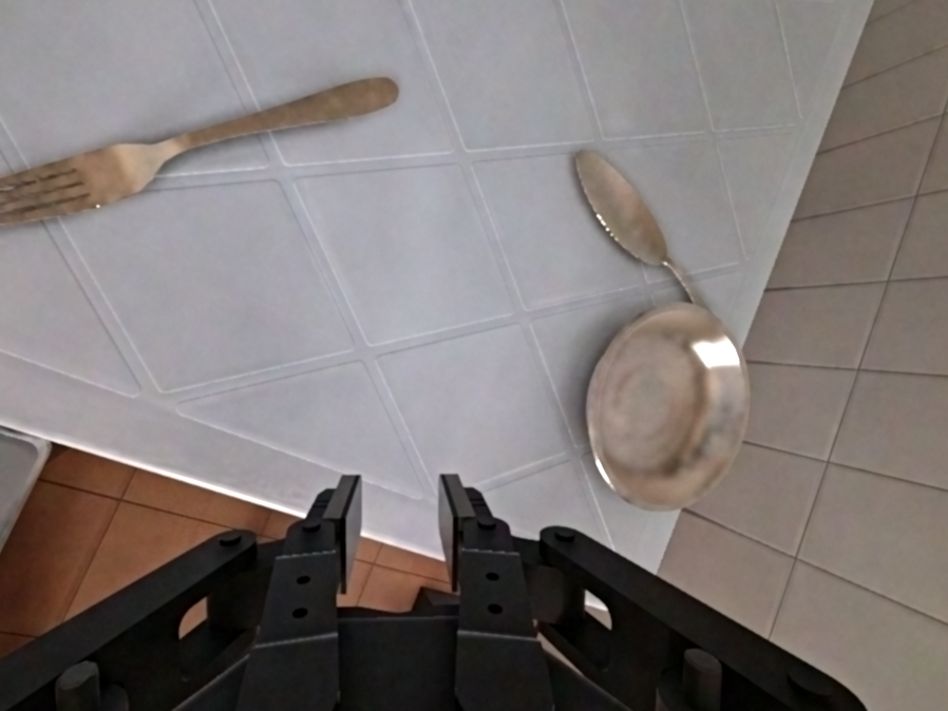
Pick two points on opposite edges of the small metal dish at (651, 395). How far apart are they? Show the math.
True size ≈ 15.1 cm
Opposite edges: (667, 302), (667, 511)
Size in pixels = 511 - 302 = 209 px
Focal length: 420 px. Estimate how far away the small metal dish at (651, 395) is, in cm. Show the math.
Distance from the camera = focal length * true size / size in pixels = 420 * 15.1 / 209 = 30.3 cm
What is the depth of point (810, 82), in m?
0.372
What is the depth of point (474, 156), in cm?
26.9
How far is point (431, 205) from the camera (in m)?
0.261
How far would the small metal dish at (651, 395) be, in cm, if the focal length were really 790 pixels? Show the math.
Distance from the camera = focal length * true size / size in pixels = 790 * 15.1 / 209 = 57.1 cm
